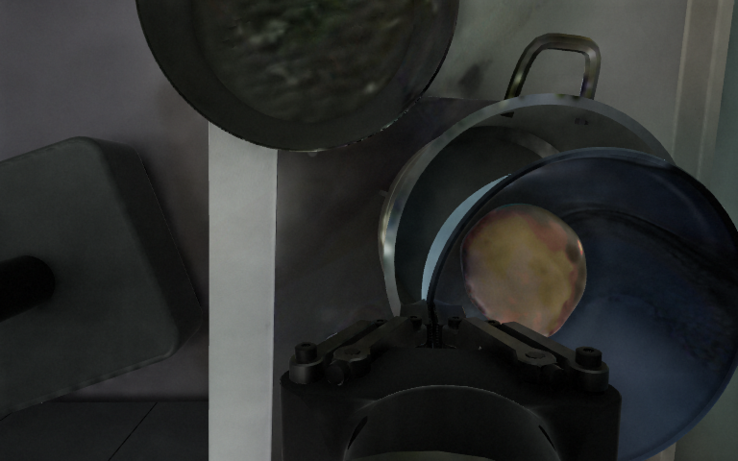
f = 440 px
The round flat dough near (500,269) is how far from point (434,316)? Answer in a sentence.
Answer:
A string stretched from point (434,316) to the round flat dough near (500,269) would measure 10.7 cm.
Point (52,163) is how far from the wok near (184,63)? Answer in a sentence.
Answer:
A string stretched from the wok near (184,63) to point (52,163) would measure 78.9 cm.
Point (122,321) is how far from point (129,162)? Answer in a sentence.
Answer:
A string stretched from point (129,162) to point (122,321) would measure 40.9 cm.
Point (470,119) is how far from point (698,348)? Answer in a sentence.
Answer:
A string stretched from point (698,348) to point (470,119) would measure 20.0 cm.
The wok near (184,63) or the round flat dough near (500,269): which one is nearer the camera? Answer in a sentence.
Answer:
Between the wok near (184,63) and the round flat dough near (500,269), the lens is nearest to the round flat dough.
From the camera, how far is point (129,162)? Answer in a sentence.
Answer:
From the viewpoint of this photo, point (129,162) is 114.8 cm away.
